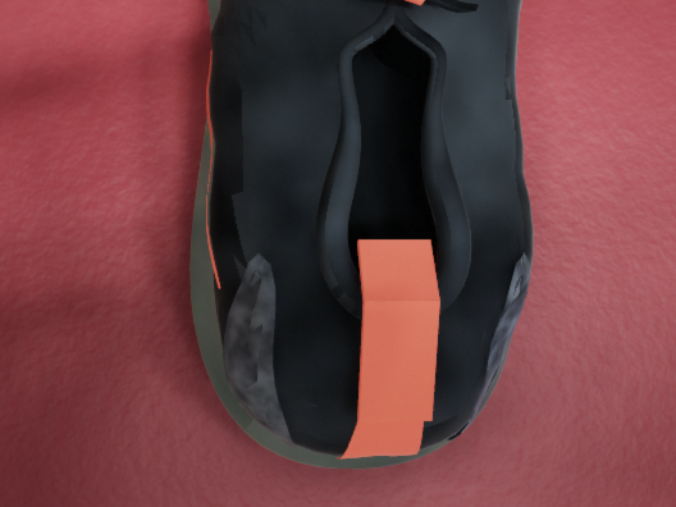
point column 489, row 138 offset from fingertips along pointing direction: 105 millimetres
point column 489, row 138 left or right of hand: right
hand lateral shift for point column 515, row 213: right: 54 millimetres
